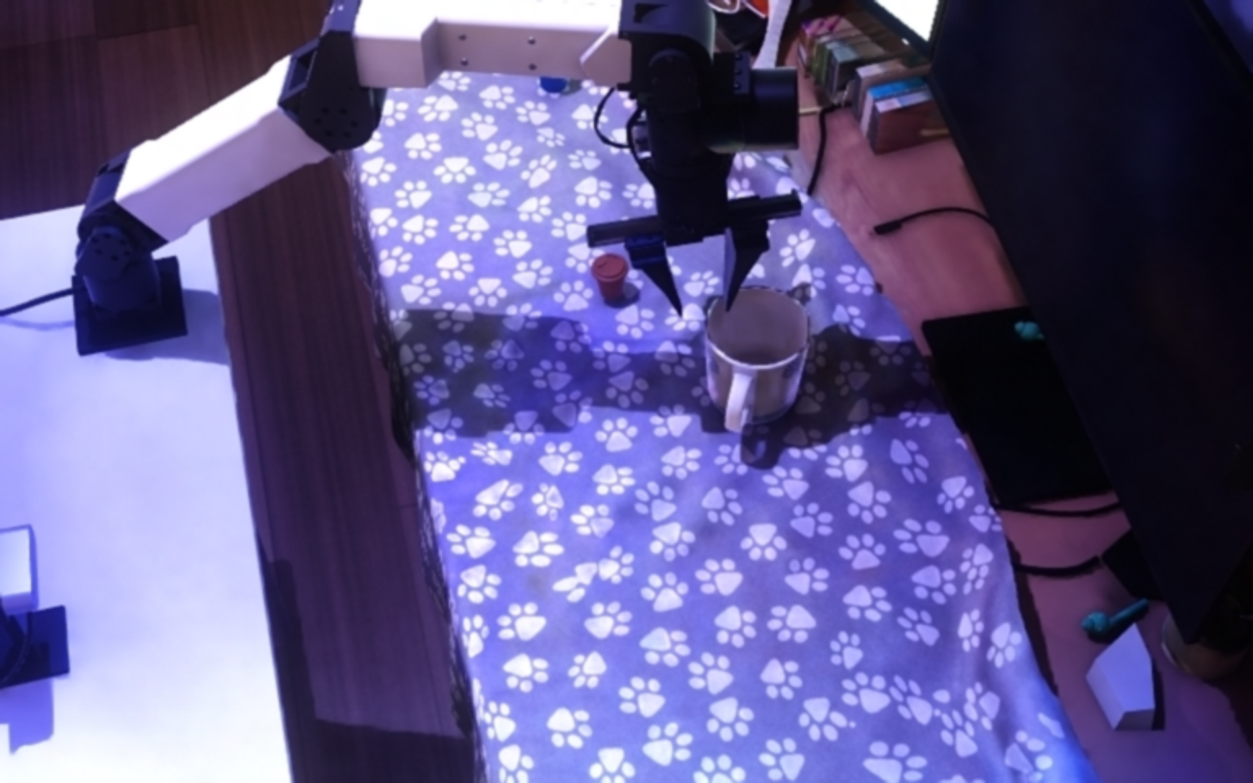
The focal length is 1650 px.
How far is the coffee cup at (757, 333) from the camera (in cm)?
139.7
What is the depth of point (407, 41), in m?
1.154
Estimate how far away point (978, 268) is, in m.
1.522
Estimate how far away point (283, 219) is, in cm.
256.6
